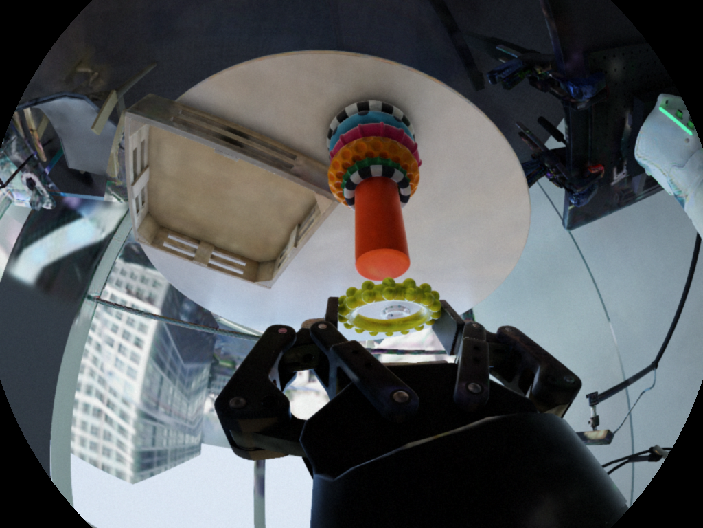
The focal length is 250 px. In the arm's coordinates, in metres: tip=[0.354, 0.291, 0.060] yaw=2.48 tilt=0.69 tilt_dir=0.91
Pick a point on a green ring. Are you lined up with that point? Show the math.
Green ring: pixel (351, 172)
Spot straight below the gripper: (384, 275)
Error right in the picture: about -0.027 m
Error up in the picture: about 0.028 m
Picture right, in the arm's axes = (cos(yaw), sin(yaw)) = (cos(2.48), sin(2.48)) = (-0.789, 0.614)
Picture up, in the arm's axes = (-sin(yaw), cos(yaw)) = (-0.614, -0.789)
Move = error right * picture right + error up * picture up = -0.027 * (-0.789, 0.614) + 0.028 * (-0.614, -0.789) = (0.004, -0.039) m
New position = tip + move = (0.354, 0.291) + (0.004, -0.039) = (0.358, 0.252) m
Length of the move = sqrt(0.004^2 + (-0.039)^2) = 0.039 m
Lined up (within 0.02 m)? 0.039 >= 0.02, so no
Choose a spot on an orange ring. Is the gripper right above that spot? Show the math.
Orange ring: pixel (400, 154)
Spot straight below the gripper: (384, 275)
Error right in the picture: about 0.015 m
Error up in the picture: about 0.044 m
Picture right, in the arm's axes = (cos(yaw), sin(yaw)) = (cos(2.48), sin(2.48)) = (-0.789, 0.614)
Picture up, in the arm's axes = (-sin(yaw), cos(yaw)) = (-0.614, -0.789)
Move = error right * picture right + error up * picture up = 0.015 * (-0.789, 0.614) + 0.044 * (-0.614, -0.789) = (-0.039, -0.026) m
New position = tip + move = (0.354, 0.291) + (-0.039, -0.026) = (0.315, 0.265) m
Length of the move = sqrt((-0.039)^2 + (-0.026)^2) = 0.047 m
Lined up (within 0.02 m)? 0.047 >= 0.02, so no
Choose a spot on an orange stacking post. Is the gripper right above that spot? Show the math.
Orange stacking post: pixel (390, 239)
Spot straight below the gripper: (384, 275)
Error right in the picture: about 0.000 m
Error up in the picture: about 0.029 m
Picture right, in the arm's axes = (cos(yaw), sin(yaw)) = (cos(2.48), sin(2.48)) = (-0.789, 0.614)
Picture up, in the arm's axes = (-sin(yaw), cos(yaw)) = (-0.614, -0.789)
Move = error right * picture right + error up * picture up = 0.000 * (-0.789, 0.614) + 0.029 * (-0.614, -0.789) = (-0.018, -0.023) m
New position = tip + move = (0.354, 0.291) + (-0.018, -0.023) = (0.336, 0.268) m
Length of the move = sqrt((-0.018)^2 + (-0.023)^2) = 0.029 m
Lined up (within 0.02 m)? 0.029 >= 0.02, so no
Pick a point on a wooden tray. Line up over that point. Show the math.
Wooden tray: pixel (275, 183)
Spot straight below the gripper: (384, 275)
Error right in the picture: about -0.131 m
Error up in the picture: about -0.066 m, after correcting for the viewing angle (in raw pixels, the point is above the landing spot)
Picture right, in the arm's axes = (cos(yaw), sin(yaw)) = (cos(2.48), sin(2.48)) = (-0.789, 0.614)
Picture up, in the arm's axes = (-sin(yaw), cos(yaw)) = (-0.614, -0.789)
Move = error right * picture right + error up * picture up = -0.131 * (-0.789, 0.614) + (-0.066) * (-0.614, -0.789) = (0.144, -0.028) m
New position = tip + move = (0.354, 0.291) + (0.144, -0.028) = (0.498, 0.263) m
Length of the move = sqrt(0.144^2 + (-0.028)^2) = 0.147 m
Lined up to begin with (within 0.02 m)? 0.147 >= 0.02, so no
